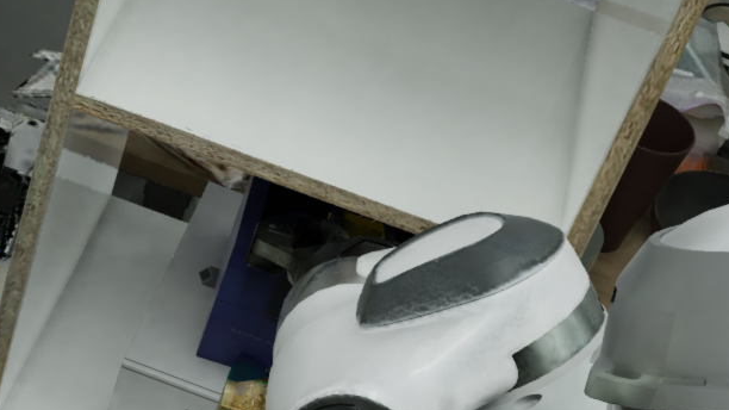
In the real scene, pixel column 462, row 193 and pixel column 337, row 141 are separated by 8 centimeters, point to point.
Along the camera's viewing axis, pixel column 232, row 72 is 113 centimeters out.
The range from the camera to pixel column 462, row 193 is 111 centimeters.
